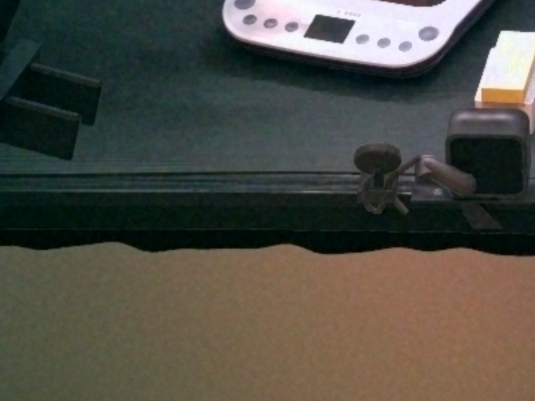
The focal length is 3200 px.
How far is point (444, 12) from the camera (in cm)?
197.3
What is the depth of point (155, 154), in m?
1.897
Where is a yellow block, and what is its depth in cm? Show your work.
Pixel: (522, 58)
Edges: (490, 60), (532, 74)
Apparent size = √((532 - 490)² + (74 - 60)²) = 44 px
True size ≈ 2.7 cm
Depth = focal length × true size / apparent size = 3200 × 2.7 / 44 = 196.4 cm
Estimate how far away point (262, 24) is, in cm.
198.6
